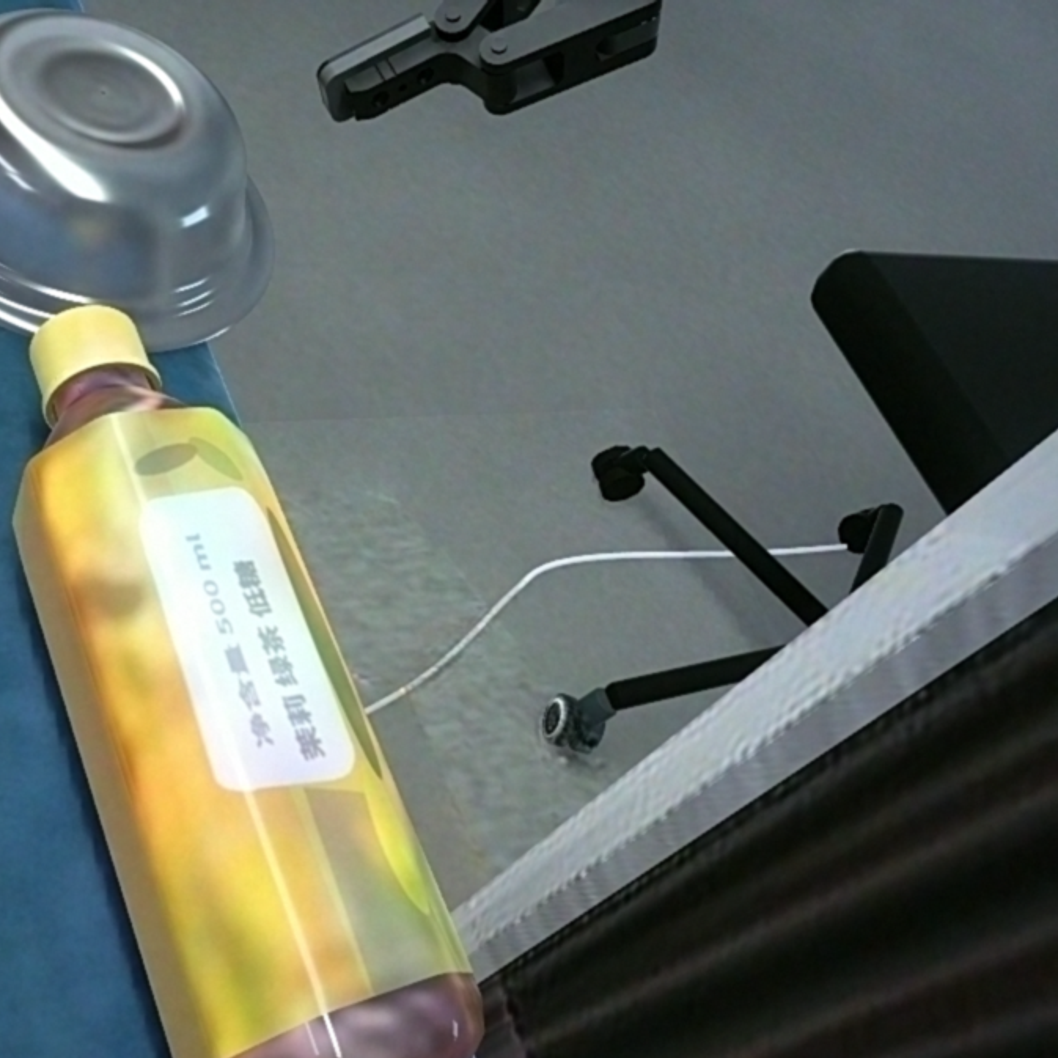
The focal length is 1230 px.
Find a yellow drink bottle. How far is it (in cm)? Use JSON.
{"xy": [230, 863], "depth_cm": 24.2}
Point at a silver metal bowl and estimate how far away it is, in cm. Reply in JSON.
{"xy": [19, 187], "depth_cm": 35.2}
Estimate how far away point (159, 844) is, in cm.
24.9
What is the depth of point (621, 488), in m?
1.52
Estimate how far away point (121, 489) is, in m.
0.28
